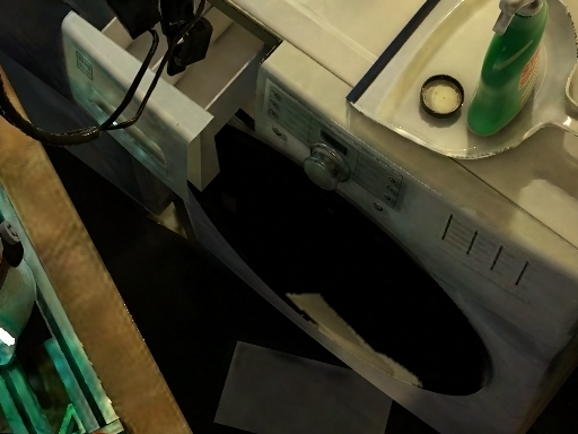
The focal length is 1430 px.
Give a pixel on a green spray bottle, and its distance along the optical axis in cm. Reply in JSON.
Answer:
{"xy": [505, 87], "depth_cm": 151.6}

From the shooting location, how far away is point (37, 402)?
1.649m

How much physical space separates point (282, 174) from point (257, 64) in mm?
138

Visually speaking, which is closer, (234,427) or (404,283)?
(404,283)

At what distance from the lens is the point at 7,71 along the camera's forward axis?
254.5 cm

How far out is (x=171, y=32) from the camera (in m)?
1.510

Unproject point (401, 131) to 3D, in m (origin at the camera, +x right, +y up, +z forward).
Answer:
(0.124, 0.094, 1.577)

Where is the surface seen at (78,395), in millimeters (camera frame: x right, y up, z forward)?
(-243, -205, 1651)

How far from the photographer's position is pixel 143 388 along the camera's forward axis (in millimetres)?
1695

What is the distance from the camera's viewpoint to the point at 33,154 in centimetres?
181.4

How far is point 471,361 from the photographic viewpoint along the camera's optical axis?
6.094ft

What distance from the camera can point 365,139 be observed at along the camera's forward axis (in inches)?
63.50

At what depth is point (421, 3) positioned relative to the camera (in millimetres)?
1675

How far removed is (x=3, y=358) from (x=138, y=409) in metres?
0.168

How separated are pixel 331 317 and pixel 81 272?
0.442 metres

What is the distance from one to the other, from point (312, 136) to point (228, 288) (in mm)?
994

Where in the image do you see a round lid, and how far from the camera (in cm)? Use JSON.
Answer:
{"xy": [446, 92], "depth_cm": 162.5}

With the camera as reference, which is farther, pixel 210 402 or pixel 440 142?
pixel 210 402

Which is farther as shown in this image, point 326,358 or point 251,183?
point 326,358
